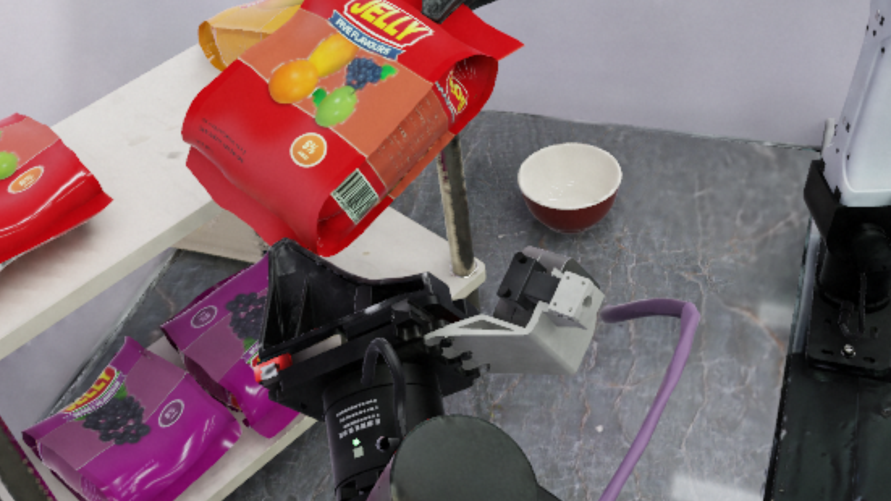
* **the round bowl width across:** 11.0 cm.
* **estimated width of the purple candy bag seen at [105, 461]:** 14.2 cm.
* **camera proximity the purple candy bag seen at [105, 461] vs the round bowl:** The purple candy bag.
* **distance from the red candy bag seen at [343, 151] to the round bowl seen at [561, 185]:** 68.8 cm.
